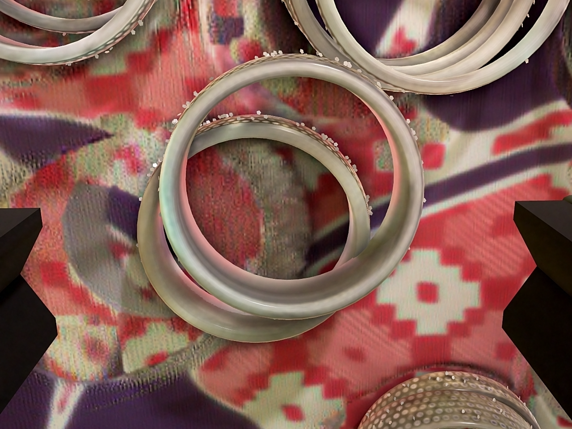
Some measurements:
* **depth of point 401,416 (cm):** 17.8
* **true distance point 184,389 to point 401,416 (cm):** 7.2
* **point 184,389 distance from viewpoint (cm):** 19.9
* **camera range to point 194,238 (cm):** 15.5
